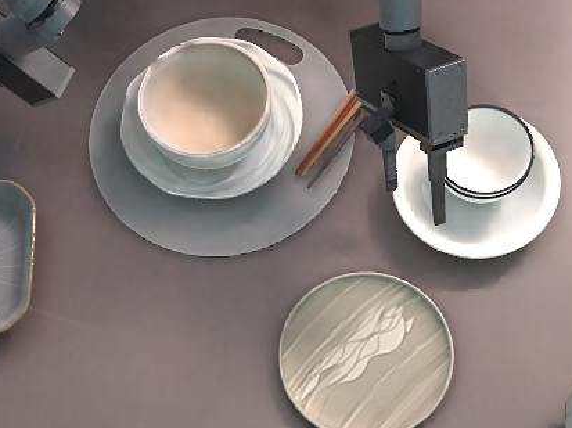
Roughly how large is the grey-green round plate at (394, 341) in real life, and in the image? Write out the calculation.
Actual size ≈ 20.3 cm
Opposite edges: (304, 417), (426, 295)
Size in pixels = sqrt((426 - 304)^2 + (417 - 295)^2) = 173 px
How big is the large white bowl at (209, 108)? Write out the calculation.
Actual size ≈ 15.9 cm
Opposite edges: (137, 104), (271, 104)
Size in pixels = 271 - 137 = 134 px
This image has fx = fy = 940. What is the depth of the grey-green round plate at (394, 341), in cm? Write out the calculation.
Depth = focal length * actual size / size in pixels = 940 * 20.3 / 173 = 110.3 cm
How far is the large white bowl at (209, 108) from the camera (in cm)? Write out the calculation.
Depth = focal length * actual size / size in pixels = 940 * 15.9 / 134 = 111.5 cm
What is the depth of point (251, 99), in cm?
116.4
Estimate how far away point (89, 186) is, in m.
1.19
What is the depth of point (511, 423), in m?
1.07
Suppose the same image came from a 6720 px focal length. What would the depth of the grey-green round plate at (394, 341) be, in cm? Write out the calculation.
Depth = focal length * actual size / size in pixels = 6720 * 20.3 / 173 = 788.5 cm
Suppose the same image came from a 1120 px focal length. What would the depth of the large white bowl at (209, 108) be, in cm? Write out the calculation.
Depth = focal length * actual size / size in pixels = 1120 * 15.9 / 134 = 132.9 cm
